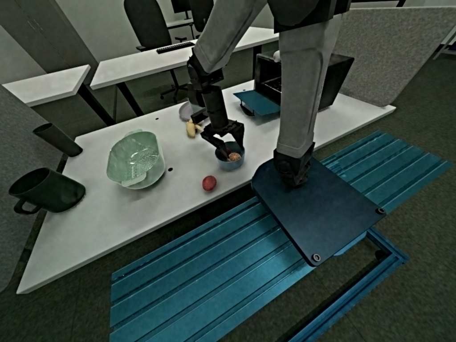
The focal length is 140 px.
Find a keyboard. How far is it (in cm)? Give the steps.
Position in the image: (170, 49)
Edge pixels: (156, 52), (193, 43)
Apparent size = √((193 - 156)² + (52 - 43)²) = 38 px
Physical size ≈ 36.1 cm
Depth = focal length × physical size / apparent size = 140 × 36.1 / 38 = 133.0 cm
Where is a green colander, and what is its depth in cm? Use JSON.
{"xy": [125, 147], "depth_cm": 59.1}
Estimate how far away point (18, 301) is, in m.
0.828
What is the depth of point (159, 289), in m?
0.331
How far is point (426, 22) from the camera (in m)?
0.481
